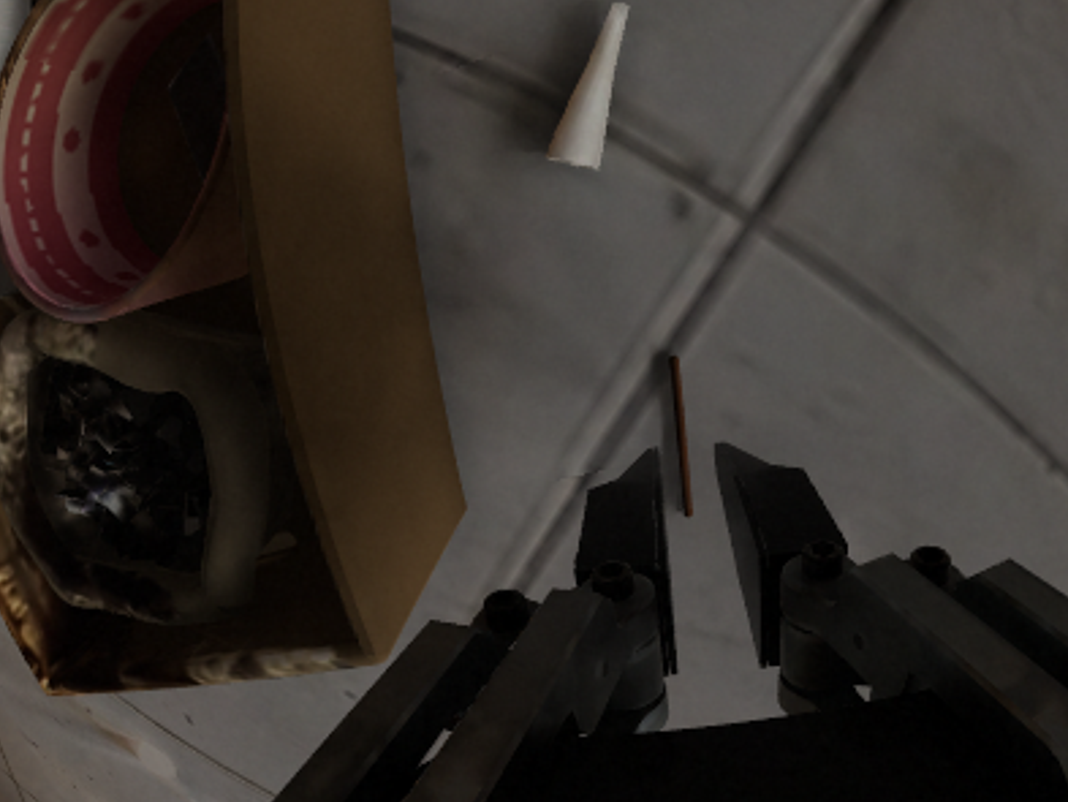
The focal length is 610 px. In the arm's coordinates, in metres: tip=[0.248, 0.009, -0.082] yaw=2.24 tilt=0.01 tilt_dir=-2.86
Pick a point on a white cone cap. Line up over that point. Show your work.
White cone cap: pixel (593, 93)
Spot straight below the gripper: (683, 437)
Offset right in the image ≈ -0.012 m
Offset up in the image ≈ 0.083 m
Image right, in the arm's axes = (cos(yaw), sin(yaw)) = (cos(2.24), sin(2.24)) = (-0.620, 0.784)
Image up, in the arm's axes = (-sin(yaw), cos(yaw)) = (-0.784, -0.620)
Move = offset right · image right + offset up · image up = -0.012 · (-0.620, 0.784) + 0.083 · (-0.784, -0.620) = (-0.058, -0.061) m
Goal = tip + move = (0.248, 0.009) + (-0.058, -0.061) = (0.190, -0.052) m
Length of the move = √((-0.058)² + (-0.061)²) = 0.084 m
Lined up already (within 0.02 m)? 0.084 ≥ 0.02, so no
